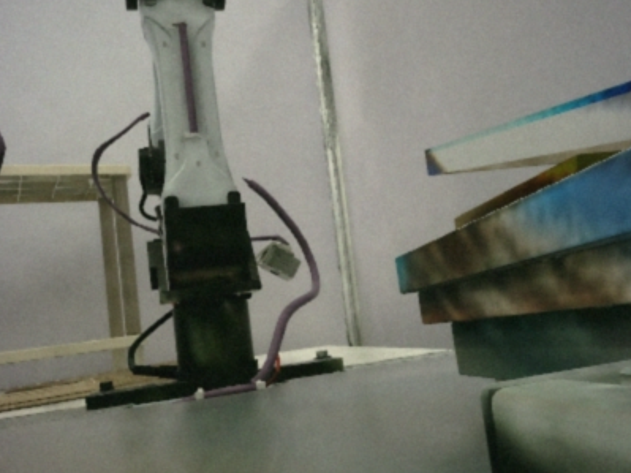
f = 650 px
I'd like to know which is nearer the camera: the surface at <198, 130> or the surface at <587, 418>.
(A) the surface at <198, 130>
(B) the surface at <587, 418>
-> B
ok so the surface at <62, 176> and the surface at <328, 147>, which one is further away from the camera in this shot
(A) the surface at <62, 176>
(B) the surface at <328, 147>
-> B
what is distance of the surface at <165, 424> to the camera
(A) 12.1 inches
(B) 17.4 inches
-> A
